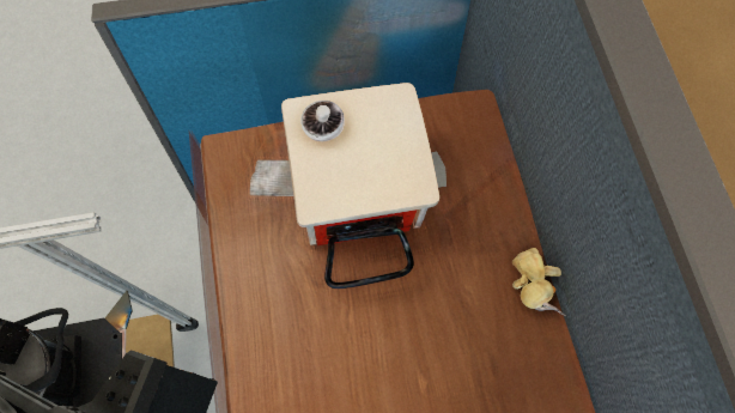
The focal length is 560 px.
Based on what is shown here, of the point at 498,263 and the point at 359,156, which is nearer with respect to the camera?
the point at 359,156

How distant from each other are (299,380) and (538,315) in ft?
0.931

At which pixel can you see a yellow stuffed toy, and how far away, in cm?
(540, 286), 63.2 cm

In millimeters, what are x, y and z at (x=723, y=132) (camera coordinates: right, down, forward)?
(526, -110, 818)

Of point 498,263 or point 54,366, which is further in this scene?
point 498,263

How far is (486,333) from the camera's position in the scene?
641 mm

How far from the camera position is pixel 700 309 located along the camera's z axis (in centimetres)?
40.4

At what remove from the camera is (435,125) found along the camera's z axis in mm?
731

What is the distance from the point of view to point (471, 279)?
0.662m

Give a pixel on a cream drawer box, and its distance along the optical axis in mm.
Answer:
(347, 168), 595 mm

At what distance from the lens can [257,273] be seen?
65.8 cm

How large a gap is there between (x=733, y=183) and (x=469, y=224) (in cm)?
41.2

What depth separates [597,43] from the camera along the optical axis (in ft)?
1.569

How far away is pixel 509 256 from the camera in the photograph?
673 mm

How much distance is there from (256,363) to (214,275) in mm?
114

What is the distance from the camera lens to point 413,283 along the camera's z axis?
0.659 m

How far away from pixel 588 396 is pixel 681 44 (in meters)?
0.583

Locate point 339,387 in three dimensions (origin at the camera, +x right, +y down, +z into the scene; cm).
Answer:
(-3.1, 20.0, 61.7)

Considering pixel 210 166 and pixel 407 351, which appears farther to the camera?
pixel 210 166
